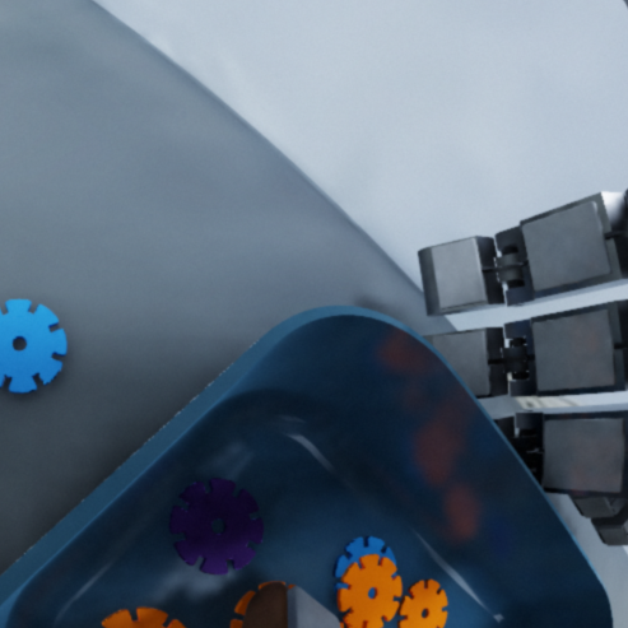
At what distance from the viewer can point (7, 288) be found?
110 millimetres

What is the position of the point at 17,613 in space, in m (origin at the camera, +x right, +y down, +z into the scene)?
(-0.074, 0.077, 0.064)

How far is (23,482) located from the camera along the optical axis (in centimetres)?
9.0

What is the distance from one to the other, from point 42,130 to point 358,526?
0.218 metres

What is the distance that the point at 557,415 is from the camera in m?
0.132

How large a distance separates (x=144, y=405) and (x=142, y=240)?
2.65 inches

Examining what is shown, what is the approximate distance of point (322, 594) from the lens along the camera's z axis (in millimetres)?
124

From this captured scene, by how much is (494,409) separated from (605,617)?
149mm

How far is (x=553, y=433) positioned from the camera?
130mm

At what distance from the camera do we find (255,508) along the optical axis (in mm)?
124

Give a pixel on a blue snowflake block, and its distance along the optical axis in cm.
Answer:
[5, 353], 10.0 cm

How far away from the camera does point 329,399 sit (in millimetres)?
145

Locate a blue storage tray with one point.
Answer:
[531, 606]

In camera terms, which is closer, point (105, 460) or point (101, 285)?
point (105, 460)

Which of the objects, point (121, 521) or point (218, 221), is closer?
point (121, 521)

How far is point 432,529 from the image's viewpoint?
6.13 inches

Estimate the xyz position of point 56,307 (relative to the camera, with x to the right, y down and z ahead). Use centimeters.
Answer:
(-8.7, -0.2, 11.9)

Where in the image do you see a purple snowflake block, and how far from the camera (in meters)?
(199,538), 0.109 meters

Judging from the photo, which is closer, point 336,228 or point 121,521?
point 121,521

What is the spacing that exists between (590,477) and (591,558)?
9.91 inches
